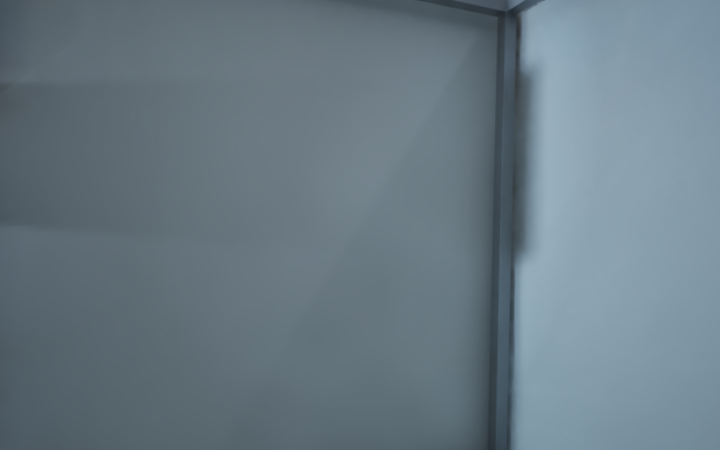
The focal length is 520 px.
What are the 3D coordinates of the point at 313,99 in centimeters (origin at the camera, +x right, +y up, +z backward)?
(-9.0, 24.1, -99.8)

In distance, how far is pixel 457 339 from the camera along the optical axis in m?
1.11

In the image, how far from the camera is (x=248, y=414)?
0.95 metres

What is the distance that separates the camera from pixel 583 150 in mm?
945

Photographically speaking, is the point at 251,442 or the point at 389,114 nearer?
the point at 251,442

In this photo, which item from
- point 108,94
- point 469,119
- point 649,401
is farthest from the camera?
point 469,119

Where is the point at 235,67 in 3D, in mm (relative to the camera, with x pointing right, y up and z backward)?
(-228, 288, -946)

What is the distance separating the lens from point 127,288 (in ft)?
2.89

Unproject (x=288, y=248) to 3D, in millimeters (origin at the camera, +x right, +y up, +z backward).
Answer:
(-135, -45, -980)

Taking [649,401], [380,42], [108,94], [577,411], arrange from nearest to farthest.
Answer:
1. [649,401]
2. [108,94]
3. [577,411]
4. [380,42]

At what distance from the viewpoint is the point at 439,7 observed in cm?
109.9

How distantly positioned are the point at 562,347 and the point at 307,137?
62.8 centimetres

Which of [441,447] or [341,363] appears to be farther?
[441,447]

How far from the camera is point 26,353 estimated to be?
2.715 ft

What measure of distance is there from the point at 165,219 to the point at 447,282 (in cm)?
57.7

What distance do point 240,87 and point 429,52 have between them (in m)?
0.41

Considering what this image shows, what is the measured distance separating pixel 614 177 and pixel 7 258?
99.7 centimetres

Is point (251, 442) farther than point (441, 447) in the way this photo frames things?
No

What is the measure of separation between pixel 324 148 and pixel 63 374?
0.59m

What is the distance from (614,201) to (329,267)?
52.3 cm

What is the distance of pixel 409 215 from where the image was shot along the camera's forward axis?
107.2 cm

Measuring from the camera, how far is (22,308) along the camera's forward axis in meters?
0.83

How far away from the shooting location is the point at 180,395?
911 millimetres
